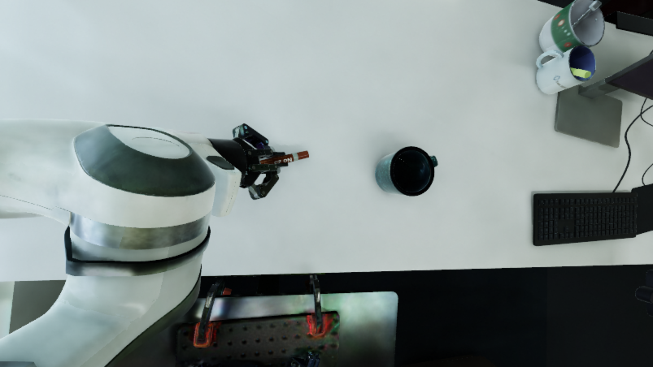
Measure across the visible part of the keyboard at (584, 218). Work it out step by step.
True span: about 15.0 cm
Opposite edges: (584, 193), (585, 241)
Span in pixels = sqrt((585 - 584)^2 + (241 - 193)^2) = 48 px
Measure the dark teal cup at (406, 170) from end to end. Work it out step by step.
True span: about 12.7 cm
Opposite edges: (376, 167), (434, 173)
Span in pixels = sqrt((434 - 376)^2 + (173 - 167)^2) = 58 px
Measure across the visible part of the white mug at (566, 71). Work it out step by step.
True span: about 10.7 cm
Opposite edges: (558, 50), (572, 86)
Span in pixels = sqrt((572 - 558)^2 + (86 - 50)^2) = 39 px
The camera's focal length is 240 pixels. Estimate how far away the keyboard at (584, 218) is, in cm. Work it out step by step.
Depth = focal length * true span / span in pixels = 240 * 15.0 / 48 = 75.0 cm
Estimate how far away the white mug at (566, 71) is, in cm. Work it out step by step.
Depth = focal length * true span / span in pixels = 240 * 10.7 / 39 = 65.8 cm
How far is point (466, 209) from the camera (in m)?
0.658
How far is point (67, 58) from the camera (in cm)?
44.1
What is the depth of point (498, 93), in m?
0.696
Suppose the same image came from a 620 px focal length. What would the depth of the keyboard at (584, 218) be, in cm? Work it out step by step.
Depth = focal length * true span / span in pixels = 620 * 15.0 / 48 = 193.8 cm
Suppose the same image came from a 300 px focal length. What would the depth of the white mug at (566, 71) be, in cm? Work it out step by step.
Depth = focal length * true span / span in pixels = 300 * 10.7 / 39 = 82.3 cm
